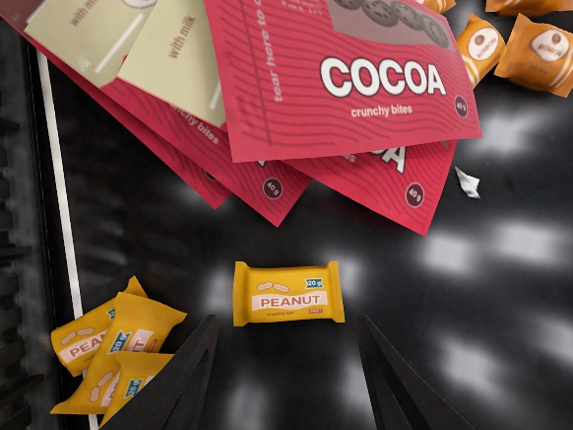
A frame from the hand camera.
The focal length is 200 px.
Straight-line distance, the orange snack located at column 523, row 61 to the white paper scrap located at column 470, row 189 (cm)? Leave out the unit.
9
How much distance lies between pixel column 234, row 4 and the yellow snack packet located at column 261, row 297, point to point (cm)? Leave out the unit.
14
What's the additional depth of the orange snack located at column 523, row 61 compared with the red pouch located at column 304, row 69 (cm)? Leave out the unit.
5
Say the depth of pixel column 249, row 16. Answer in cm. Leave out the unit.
8
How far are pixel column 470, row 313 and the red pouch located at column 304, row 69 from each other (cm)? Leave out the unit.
19
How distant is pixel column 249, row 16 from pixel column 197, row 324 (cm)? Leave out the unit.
18
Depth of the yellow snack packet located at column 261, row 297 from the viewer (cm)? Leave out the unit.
13
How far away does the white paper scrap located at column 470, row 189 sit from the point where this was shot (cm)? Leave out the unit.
14
